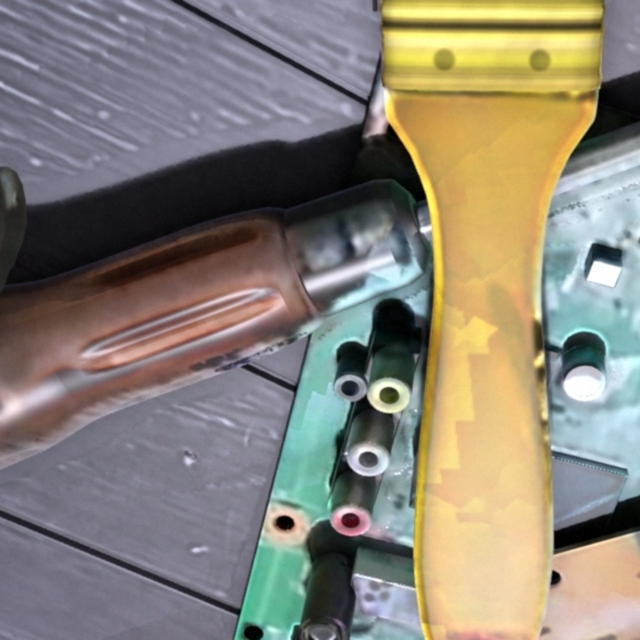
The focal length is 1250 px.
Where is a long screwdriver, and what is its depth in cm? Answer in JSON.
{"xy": [12, 395], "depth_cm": 21.5}
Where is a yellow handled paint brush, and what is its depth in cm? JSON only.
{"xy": [487, 475], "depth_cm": 22.5}
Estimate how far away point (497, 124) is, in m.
0.20
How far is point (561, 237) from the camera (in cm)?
23.0
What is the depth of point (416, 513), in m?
0.23
